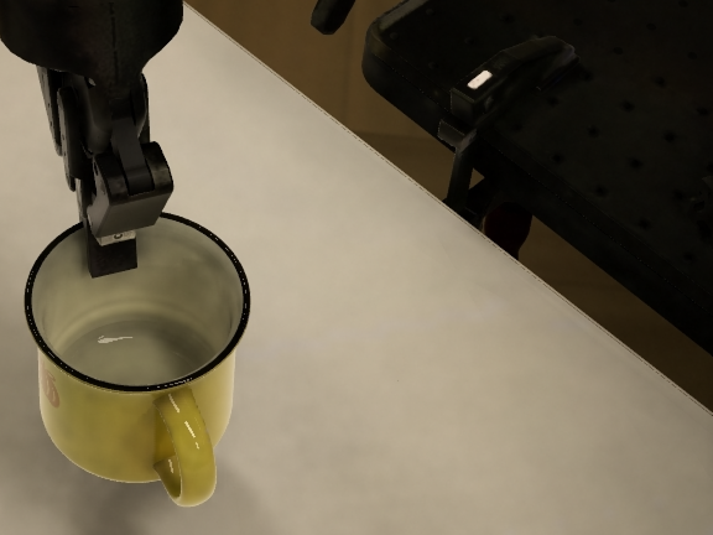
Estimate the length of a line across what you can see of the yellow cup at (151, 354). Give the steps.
Actual size ≈ 9.2 cm
Endpoints: (29, 331), (233, 370)
Size in the image = √((233 - 29)² + (370 - 331)²) = 208 px
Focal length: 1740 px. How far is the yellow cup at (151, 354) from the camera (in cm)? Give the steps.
Depth = focal length × actual size / size in the image = 1740 × 9.2 / 208 = 77.0 cm
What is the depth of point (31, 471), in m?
0.841
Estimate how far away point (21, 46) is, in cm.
67.8
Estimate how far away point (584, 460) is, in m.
0.861
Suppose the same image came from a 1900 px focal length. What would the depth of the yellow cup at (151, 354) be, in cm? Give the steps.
Depth = focal length × actual size / size in the image = 1900 × 9.2 / 208 = 84.0 cm
